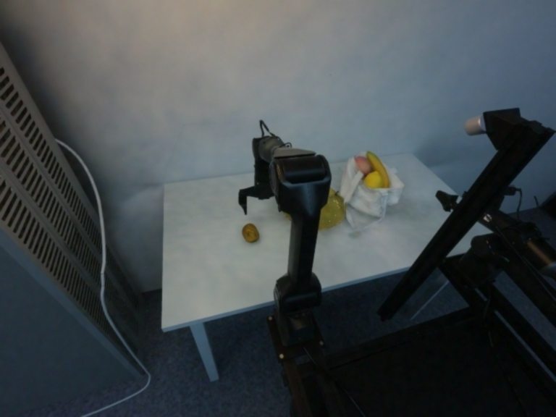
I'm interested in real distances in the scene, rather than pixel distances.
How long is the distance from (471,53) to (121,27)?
4.085 ft

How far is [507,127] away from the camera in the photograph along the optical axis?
1.228ft

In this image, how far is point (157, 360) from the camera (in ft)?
4.269

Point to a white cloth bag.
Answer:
(372, 198)

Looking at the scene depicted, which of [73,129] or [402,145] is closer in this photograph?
[73,129]

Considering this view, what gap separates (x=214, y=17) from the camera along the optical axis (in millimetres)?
758

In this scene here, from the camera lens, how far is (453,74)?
1.128 metres

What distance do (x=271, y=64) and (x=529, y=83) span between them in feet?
4.213

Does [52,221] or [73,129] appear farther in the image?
[73,129]

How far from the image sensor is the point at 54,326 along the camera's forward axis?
2.585 feet

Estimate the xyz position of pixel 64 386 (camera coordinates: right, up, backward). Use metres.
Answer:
(-0.834, -0.696, -1.061)

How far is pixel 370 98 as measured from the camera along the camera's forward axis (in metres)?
1.088

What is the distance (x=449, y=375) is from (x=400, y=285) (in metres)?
0.263

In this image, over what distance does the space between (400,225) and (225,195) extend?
0.672m

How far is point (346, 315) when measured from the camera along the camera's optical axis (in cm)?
153.2

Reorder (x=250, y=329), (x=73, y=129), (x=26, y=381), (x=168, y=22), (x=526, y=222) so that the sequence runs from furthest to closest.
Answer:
(x=250, y=329) > (x=26, y=381) > (x=73, y=129) > (x=168, y=22) > (x=526, y=222)

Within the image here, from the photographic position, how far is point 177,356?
4.333 ft

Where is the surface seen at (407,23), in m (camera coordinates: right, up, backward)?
(0.442, 0.630, -0.926)
